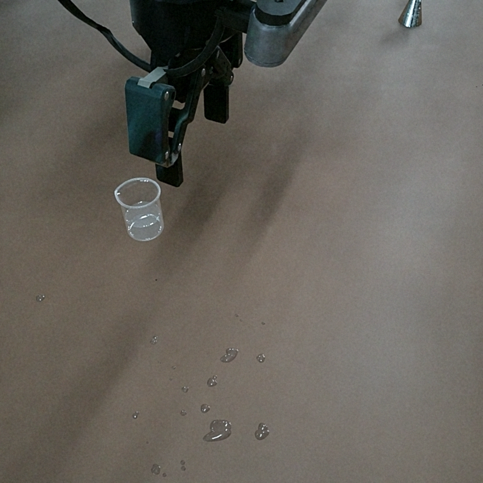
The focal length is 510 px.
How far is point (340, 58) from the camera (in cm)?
87.1
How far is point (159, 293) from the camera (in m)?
0.55
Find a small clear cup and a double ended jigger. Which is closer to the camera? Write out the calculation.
Small clear cup: pixel (140, 226), depth: about 57.6 cm
Double ended jigger: pixel (412, 20), depth: about 93.4 cm
Depths: 57.6 < 93.4
Closer: small clear cup
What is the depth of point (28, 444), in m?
0.45
